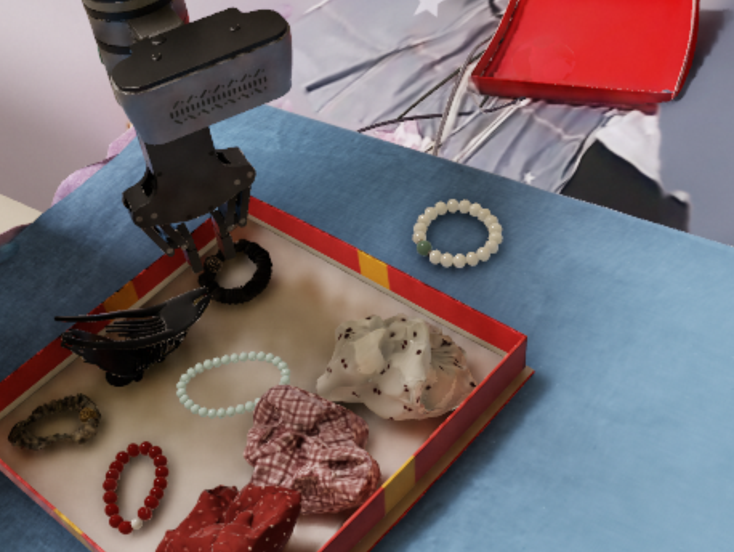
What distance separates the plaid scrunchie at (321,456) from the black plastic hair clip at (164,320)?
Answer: around 6.8in
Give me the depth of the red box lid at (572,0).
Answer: around 60.7in
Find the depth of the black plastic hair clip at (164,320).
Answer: around 29.4in
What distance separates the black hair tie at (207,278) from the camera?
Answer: around 31.5in
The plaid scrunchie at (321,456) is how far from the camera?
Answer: around 25.2in
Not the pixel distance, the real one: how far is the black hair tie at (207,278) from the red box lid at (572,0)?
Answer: around 36.5in
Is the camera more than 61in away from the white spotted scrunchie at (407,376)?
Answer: nope
